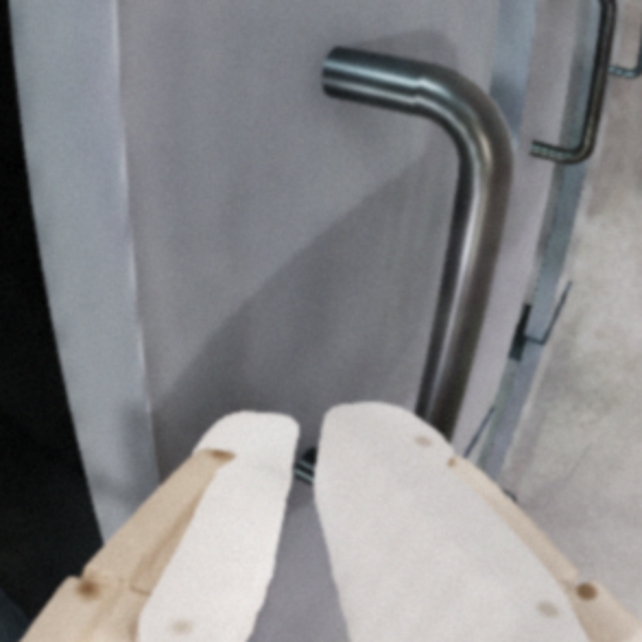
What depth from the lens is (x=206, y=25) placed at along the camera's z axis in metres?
0.063

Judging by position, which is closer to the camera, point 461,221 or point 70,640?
point 70,640

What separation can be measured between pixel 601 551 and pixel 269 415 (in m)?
1.133

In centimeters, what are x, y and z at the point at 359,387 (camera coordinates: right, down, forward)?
(0.9, 1.6, 15.5)

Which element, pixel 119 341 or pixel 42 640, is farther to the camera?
pixel 119 341

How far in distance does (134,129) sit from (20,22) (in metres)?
0.019

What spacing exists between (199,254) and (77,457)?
32.4 cm

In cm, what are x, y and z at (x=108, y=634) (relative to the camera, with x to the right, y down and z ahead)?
(-2.0, 3.3, 5.9)

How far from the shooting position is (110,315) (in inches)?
2.96

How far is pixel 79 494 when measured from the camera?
1.193ft

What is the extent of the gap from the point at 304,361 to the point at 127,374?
45 mm

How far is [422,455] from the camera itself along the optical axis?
0.277 feet

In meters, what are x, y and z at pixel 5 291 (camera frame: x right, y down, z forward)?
(-0.167, -0.010, 0.315)

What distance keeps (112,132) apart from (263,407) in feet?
0.207

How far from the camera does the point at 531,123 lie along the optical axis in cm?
29.2

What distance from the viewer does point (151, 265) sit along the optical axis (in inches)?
2.80

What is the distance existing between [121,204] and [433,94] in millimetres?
44

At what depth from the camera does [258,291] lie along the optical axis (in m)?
0.095

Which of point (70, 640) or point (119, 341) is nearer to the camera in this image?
point (70, 640)

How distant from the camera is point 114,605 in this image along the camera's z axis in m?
0.062

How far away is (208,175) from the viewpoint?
7.4 centimetres
